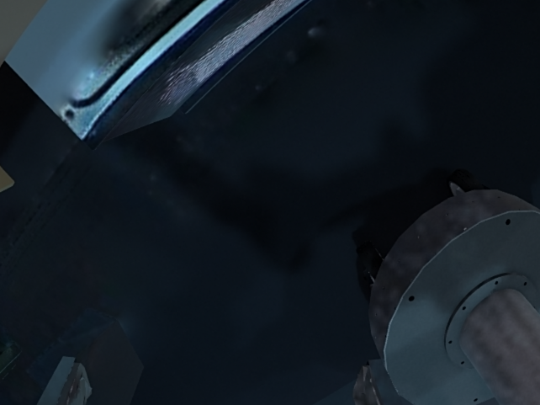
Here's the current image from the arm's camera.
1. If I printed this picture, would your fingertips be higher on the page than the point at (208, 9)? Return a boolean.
False.
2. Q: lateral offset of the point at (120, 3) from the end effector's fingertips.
4.6 in left.
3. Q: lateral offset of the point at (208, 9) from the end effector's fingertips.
0.9 in left.
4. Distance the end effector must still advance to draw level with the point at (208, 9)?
Something like 13.0 in.
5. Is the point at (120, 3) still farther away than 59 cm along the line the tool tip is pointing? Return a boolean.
False
